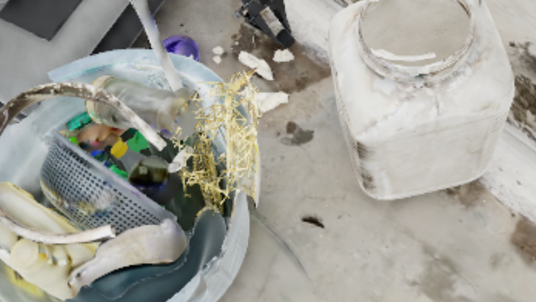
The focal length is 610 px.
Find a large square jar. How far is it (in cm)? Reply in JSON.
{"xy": [436, 36], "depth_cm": 103.4}
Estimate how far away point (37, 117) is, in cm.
107.4
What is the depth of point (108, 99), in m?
0.95
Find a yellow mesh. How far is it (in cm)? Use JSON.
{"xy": [239, 82], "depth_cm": 87.4}
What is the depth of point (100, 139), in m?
1.09
